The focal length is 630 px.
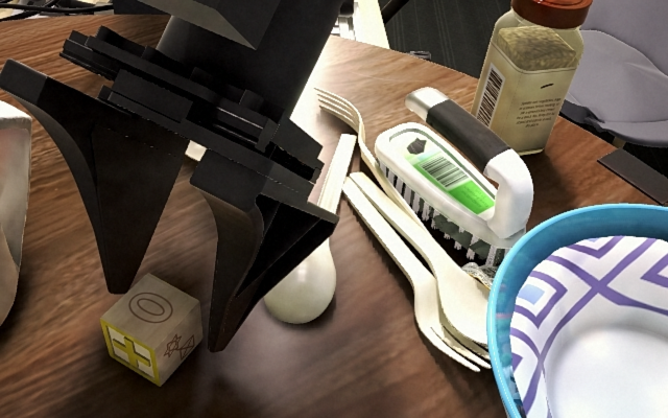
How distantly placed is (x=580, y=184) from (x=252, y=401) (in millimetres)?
254

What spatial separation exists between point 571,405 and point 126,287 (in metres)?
0.204

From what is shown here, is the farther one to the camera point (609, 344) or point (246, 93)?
point (609, 344)

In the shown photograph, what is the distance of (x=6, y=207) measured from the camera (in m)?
0.307

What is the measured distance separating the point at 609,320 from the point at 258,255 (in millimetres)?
161

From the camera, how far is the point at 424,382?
0.293m

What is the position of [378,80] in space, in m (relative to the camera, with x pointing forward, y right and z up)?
(0.470, 0.033, 0.095)

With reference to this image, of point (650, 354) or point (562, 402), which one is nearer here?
point (562, 402)

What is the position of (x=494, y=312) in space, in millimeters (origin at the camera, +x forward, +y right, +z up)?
(240, 61, -39)

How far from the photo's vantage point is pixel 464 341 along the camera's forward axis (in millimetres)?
303

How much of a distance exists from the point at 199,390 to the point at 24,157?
0.441 ft

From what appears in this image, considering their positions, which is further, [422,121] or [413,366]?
[422,121]

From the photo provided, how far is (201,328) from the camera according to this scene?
29.1cm

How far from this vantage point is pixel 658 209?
294 mm

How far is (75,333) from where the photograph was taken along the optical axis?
0.293 m

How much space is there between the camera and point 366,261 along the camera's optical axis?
0.342 meters

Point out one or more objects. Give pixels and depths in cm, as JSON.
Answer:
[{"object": "scrub brush", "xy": [421, 158], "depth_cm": 36.7}, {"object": "cube", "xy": [156, 327], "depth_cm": 26.5}, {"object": "fork", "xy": [379, 176], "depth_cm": 37.5}, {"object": "spoon", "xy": [466, 291], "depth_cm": 32.3}, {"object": "seasoning jar", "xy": [515, 75], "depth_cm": 37.3}, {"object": "plastic utensil", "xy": [424, 310], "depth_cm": 31.7}]

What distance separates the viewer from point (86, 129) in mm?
234
